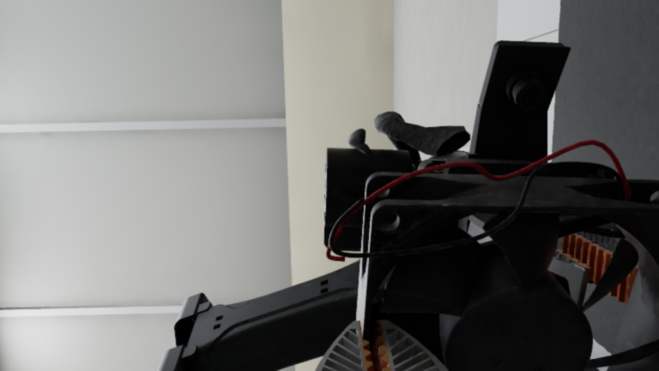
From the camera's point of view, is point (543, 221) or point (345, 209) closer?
point (543, 221)

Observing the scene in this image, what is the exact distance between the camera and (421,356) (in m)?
0.126

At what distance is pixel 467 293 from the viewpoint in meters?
0.137

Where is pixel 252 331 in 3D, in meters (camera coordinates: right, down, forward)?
(-0.061, 0.115, 0.377)

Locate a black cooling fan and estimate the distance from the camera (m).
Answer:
(462, 300), 0.136 m

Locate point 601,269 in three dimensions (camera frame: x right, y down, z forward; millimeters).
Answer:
(109, 34, 191)

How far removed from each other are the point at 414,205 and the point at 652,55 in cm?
42.9

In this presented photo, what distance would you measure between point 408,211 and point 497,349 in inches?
1.98

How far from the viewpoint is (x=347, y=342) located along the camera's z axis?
5.24 inches

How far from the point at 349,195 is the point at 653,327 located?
0.639ft

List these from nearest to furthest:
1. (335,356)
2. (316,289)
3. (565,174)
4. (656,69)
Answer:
(335,356) → (565,174) → (316,289) → (656,69)

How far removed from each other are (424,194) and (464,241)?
25mm

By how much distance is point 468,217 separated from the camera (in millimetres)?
231

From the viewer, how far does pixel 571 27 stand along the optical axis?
0.571 m

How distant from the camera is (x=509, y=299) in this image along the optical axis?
0.131 metres

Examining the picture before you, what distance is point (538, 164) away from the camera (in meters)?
0.135

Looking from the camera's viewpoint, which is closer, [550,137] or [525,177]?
[525,177]

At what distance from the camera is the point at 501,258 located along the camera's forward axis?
0.480 ft
